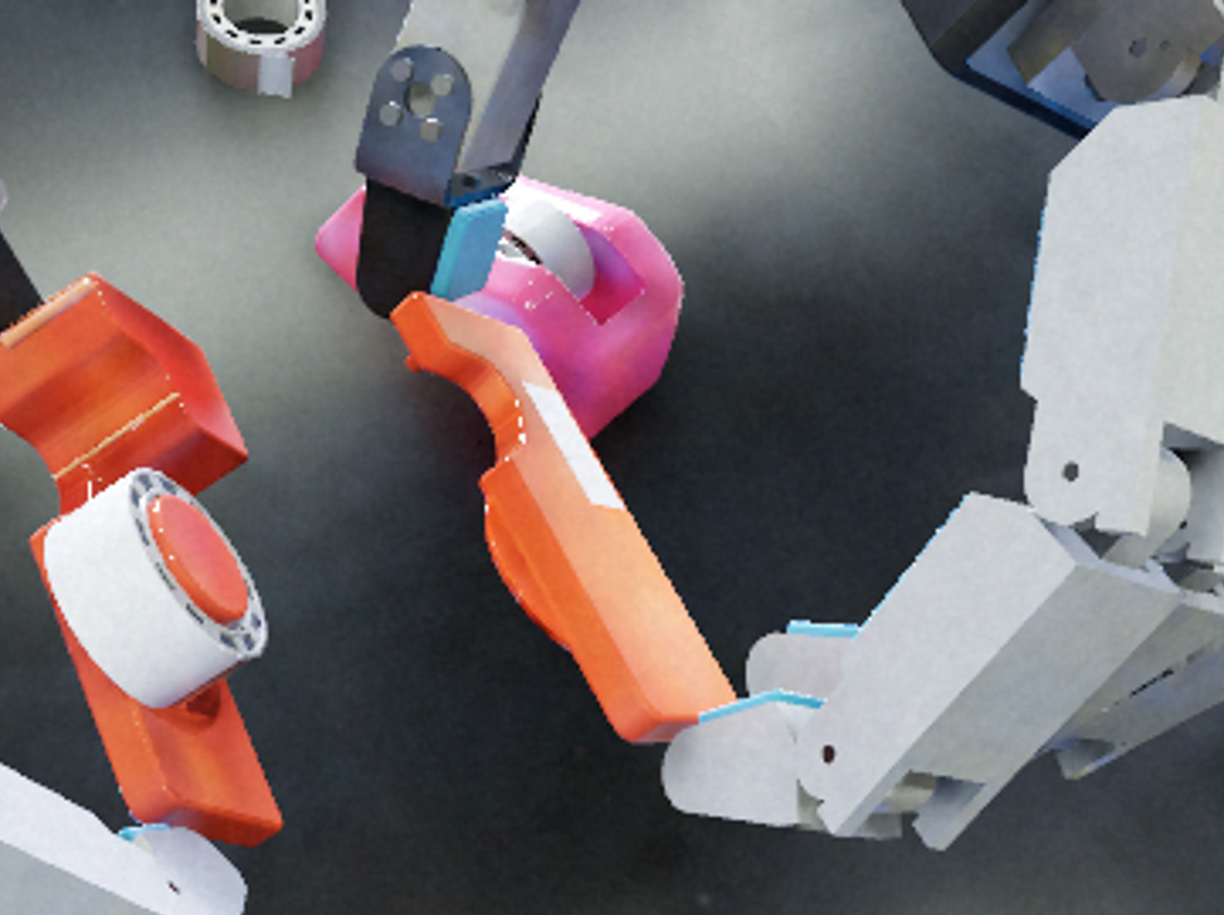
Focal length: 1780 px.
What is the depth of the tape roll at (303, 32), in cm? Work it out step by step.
Real size ≈ 3.9 cm
Opposite edges: (196, 49), (322, 49)
Size in pixels = 322 - 196 = 126 px
Distance from the camera = focal length × real size / size in pixels = 1780 × 3.9 / 126 = 55.1 cm
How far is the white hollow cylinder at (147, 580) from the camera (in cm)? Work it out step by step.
Real size ≈ 3.5 cm
Opposite edges: (92, 498), (216, 684)
Size in pixels = √((216 - 92)² + (684 - 498)²) = 224 px
Distance from the camera = focal length × real size / size in pixels = 1780 × 3.5 / 224 = 27.8 cm
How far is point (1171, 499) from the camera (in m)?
0.247
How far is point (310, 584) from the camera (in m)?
0.473
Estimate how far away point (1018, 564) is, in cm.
24.9
